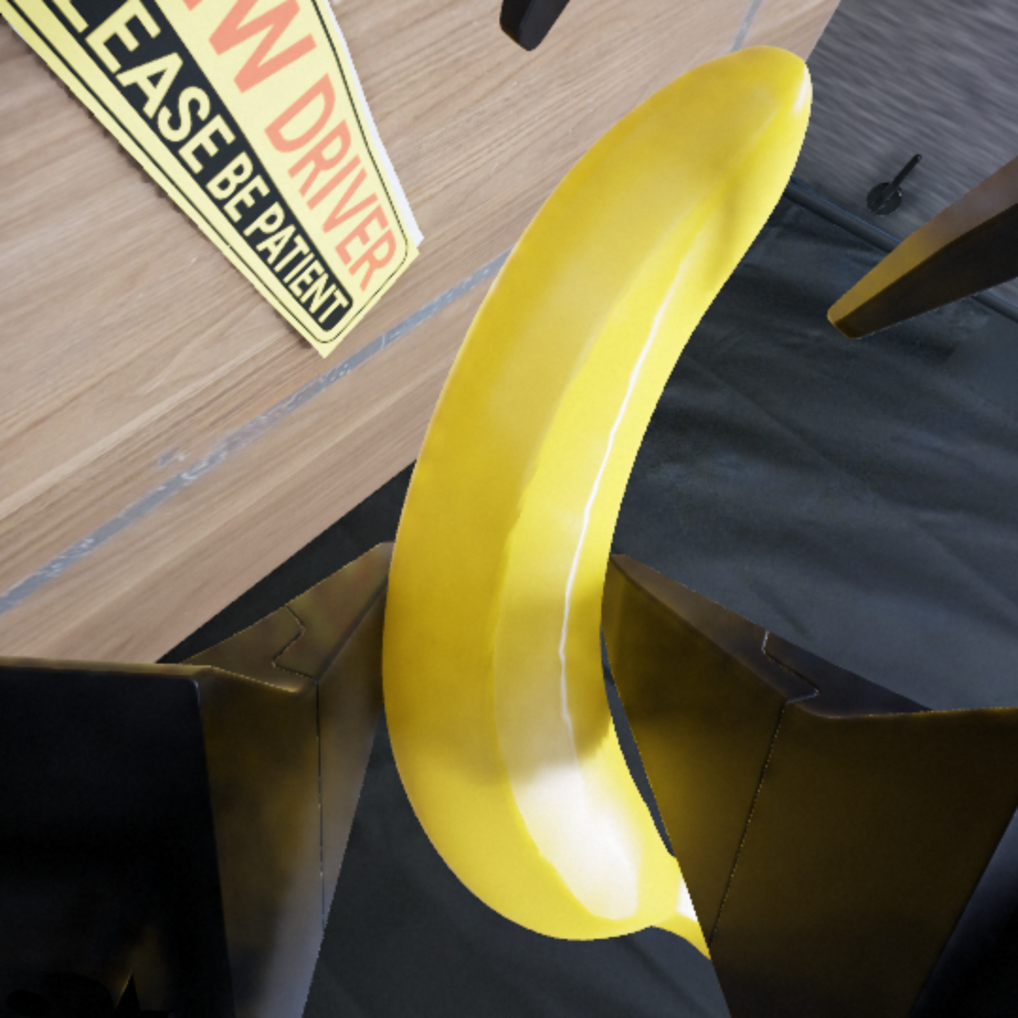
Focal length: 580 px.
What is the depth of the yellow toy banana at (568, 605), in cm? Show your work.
Real span ≈ 12.7 cm
Endpoints: (530, 929), (626, 115)
Span in the image = √((626 − 530)² + (929 − 115)²) = 820 px
Distance from the camera = focal length × real span / span in the image = 580 × 12.7 / 820 = 9.0 cm
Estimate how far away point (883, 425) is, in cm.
76.2
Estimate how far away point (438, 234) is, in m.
0.421
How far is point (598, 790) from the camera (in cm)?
9.0
